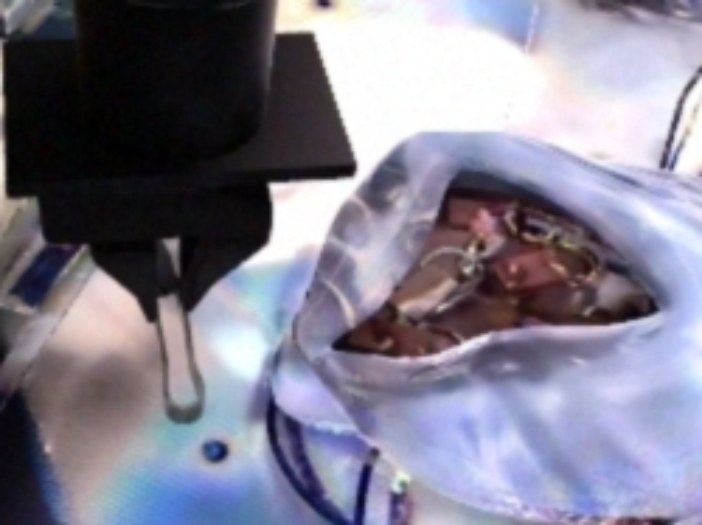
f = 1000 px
For this image, determine the depth of the surface at [613, 509]. (Unit: centimeters)
Answer:
It's about 34.2 centimetres away.
Let me know the depth of the surface at [650, 332]. (Unit: centimeters)
Answer:
36.8 centimetres or so.
Give me the depth of the surface at [666, 313]. (Unit: centimeters)
Answer:
Close to 37.3 centimetres.
Estimate the camera's range to the surface at [492, 436]. (Unit: centimeters)
Answer:
33.6 centimetres or so.
Calculate the distance from the surface at [666, 313] to the surface at [658, 374]. (Unit: centimeters)
Answer:
3.5 centimetres
Report the depth value at the surface at [658, 374]. (Unit: centimeters)
Answer:
Its depth is about 34.6 centimetres.
